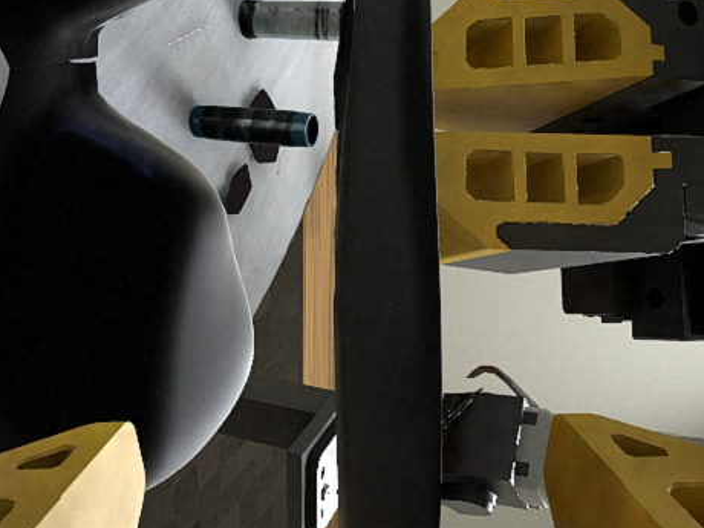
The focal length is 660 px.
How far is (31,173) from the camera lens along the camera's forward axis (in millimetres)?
174

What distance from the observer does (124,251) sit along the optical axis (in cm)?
17.6

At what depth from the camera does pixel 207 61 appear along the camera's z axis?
1.015 ft

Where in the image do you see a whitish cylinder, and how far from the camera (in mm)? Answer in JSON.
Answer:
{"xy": [251, 22], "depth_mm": 326}

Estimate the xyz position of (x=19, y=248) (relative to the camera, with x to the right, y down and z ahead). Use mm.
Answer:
(-86, -4, 174)

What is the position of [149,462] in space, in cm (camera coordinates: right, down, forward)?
(-6.0, 5.9, 19.9)

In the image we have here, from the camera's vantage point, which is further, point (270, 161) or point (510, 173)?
point (270, 161)

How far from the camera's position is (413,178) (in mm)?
75

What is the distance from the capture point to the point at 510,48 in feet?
0.472

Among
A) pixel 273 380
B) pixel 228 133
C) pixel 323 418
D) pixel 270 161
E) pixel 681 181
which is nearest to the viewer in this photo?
pixel 681 181

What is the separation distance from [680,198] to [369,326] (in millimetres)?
97

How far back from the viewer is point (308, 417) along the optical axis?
56.7 centimetres

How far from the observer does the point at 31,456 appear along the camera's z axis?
8.2 centimetres

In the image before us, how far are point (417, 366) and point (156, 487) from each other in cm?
175.1

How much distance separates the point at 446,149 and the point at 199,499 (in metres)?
1.915

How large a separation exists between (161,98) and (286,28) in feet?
0.253

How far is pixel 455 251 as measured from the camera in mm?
153

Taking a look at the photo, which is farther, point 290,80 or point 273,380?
point 273,380
